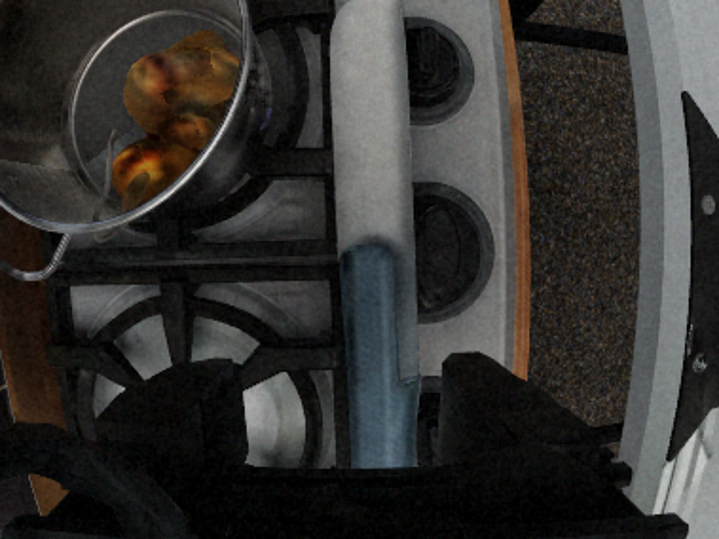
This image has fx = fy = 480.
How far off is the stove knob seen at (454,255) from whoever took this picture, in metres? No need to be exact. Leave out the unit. 0.18
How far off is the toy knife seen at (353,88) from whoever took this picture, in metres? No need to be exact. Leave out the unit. 0.17
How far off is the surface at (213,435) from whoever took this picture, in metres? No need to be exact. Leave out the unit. 0.08
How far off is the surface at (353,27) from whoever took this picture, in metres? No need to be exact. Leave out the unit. 0.17
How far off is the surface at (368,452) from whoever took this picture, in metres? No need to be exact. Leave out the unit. 0.18
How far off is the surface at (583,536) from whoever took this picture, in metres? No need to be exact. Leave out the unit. 0.05
